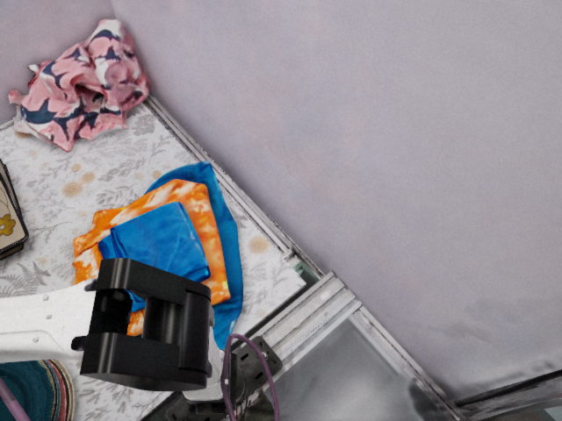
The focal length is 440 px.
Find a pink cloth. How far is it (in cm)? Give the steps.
Location: (105, 67)
Edge pixels: (21, 132), (140, 58)
Span in the image = √((140 - 21)² + (132 - 58)²) = 140 px
Real span ≈ 30.8 cm
Depth = focal length · real span / span in the image = 440 · 30.8 / 140 = 96.8 cm
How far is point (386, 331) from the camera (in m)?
0.828
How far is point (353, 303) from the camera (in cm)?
85.8
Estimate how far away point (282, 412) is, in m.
0.745
